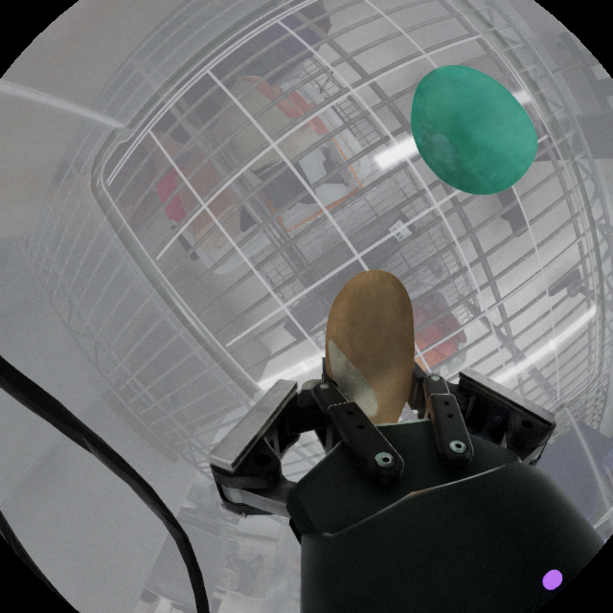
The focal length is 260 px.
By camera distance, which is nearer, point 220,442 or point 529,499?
point 529,499

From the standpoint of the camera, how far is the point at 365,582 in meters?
0.025

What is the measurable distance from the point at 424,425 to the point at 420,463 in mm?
22

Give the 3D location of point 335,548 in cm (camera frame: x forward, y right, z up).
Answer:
(3.6, 0.6, -4.7)

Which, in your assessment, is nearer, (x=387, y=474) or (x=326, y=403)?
(x=387, y=474)

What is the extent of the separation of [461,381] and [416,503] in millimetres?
99

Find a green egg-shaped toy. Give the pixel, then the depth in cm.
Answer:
[469,131], 7.2 cm

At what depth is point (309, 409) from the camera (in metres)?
0.115

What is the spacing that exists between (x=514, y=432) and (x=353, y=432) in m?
0.066

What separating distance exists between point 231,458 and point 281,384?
2.02 inches

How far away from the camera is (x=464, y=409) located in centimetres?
11.2

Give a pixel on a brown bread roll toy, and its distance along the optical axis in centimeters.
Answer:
(364, 306), 12.2 centimeters

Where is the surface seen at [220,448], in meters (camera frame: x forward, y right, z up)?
(0.073, -0.028, -0.046)

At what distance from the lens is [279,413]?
101 millimetres

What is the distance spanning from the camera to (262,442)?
0.269ft

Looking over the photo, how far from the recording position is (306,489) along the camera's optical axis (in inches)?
2.53

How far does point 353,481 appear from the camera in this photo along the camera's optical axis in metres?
0.066

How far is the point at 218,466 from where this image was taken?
0.226 feet

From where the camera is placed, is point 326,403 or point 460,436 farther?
point 326,403
